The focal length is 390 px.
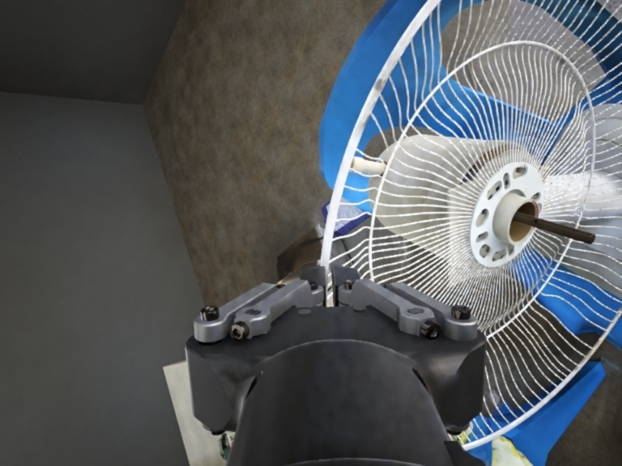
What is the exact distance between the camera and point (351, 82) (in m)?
0.50

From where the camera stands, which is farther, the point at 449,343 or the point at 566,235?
the point at 566,235

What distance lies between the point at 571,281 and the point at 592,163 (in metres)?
0.33

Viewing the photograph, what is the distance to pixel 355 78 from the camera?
50.1cm

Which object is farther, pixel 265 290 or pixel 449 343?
pixel 265 290

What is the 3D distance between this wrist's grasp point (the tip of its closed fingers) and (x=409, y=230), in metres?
0.16

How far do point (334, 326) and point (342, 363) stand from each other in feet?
0.15

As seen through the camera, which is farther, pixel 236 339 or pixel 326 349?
pixel 236 339

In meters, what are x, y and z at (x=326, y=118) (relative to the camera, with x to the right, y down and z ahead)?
(0.022, -0.158, 0.536)

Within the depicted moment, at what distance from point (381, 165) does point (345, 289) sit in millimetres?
243

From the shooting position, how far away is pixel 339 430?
6.3 cm

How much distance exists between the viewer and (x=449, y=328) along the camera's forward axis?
0.384ft

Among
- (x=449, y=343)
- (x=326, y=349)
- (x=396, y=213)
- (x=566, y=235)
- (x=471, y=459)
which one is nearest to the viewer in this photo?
(x=471, y=459)

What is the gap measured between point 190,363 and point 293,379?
5.0 centimetres

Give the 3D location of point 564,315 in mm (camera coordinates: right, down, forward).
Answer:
(427, 139, 658)

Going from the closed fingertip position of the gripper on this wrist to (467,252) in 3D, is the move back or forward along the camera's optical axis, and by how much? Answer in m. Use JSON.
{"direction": "forward", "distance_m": 0.098}

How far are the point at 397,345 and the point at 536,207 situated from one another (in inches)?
11.19

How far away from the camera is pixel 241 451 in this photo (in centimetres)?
7.0

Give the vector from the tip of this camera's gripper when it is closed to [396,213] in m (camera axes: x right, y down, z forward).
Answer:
(0.072, -0.039, 0.137)

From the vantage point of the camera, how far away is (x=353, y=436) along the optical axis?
62 mm

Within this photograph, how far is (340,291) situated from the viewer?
164 mm

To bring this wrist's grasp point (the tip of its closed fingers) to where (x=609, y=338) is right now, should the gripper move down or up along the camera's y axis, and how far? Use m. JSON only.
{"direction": "down", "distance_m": 0.147}

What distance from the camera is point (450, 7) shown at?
1.471 feet

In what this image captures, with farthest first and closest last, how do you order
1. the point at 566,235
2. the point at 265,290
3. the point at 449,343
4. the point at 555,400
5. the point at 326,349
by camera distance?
the point at 555,400 > the point at 566,235 > the point at 265,290 > the point at 449,343 > the point at 326,349

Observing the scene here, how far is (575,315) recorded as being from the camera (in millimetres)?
647

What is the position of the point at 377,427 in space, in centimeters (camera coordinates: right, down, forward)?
(1.1, 3.2, 6.4)

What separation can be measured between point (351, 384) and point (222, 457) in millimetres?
1014
